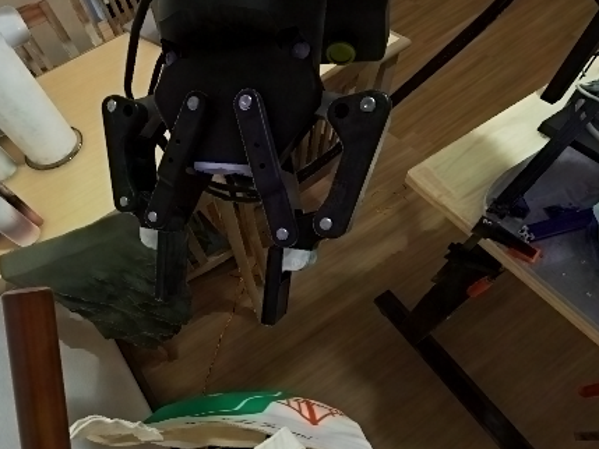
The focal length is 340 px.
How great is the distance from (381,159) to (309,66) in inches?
71.20

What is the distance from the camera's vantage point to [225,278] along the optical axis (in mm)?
1514

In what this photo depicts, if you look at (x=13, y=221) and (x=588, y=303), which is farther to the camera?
(x=13, y=221)

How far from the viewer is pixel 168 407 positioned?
22.74 inches

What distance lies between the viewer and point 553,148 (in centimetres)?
72.2

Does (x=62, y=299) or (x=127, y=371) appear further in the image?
(x=127, y=371)

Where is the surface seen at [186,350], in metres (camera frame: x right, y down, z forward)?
(-0.475, 0.529, 1.325)

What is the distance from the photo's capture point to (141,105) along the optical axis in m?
0.17

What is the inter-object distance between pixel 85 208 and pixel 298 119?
32.10 inches

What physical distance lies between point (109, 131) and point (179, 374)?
134.0 cm

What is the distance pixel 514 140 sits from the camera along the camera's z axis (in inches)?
30.61

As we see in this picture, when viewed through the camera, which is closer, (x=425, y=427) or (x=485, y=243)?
(x=485, y=243)

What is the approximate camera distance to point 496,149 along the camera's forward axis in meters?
0.76

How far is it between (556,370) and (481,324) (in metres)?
0.26

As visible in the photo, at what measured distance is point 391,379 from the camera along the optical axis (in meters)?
1.28

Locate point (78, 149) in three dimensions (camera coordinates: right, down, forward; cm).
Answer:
(-60.8, -20.2, 88.8)

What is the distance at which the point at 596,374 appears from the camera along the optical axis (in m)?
1.30
